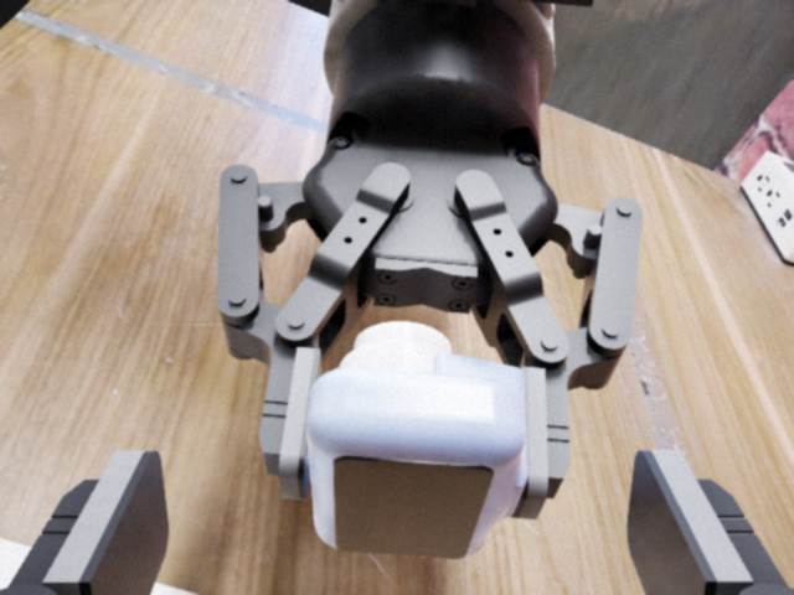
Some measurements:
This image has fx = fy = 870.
Is point (184, 336) on the left or right of the gripper as seen in the photo? Pretty sure it's left.
vertical gripper-frame offset to point (634, 272)? Jog 0.1 cm up.
sideways offset point (634, 272) vs gripper 7.2 cm right, roughly.
Check whether point (478, 279) lies right of the TCP. Write 1 for yes and 0 for no. 1
how much further forward from fingertips to point (634, 272) I'd say 10.8 cm.
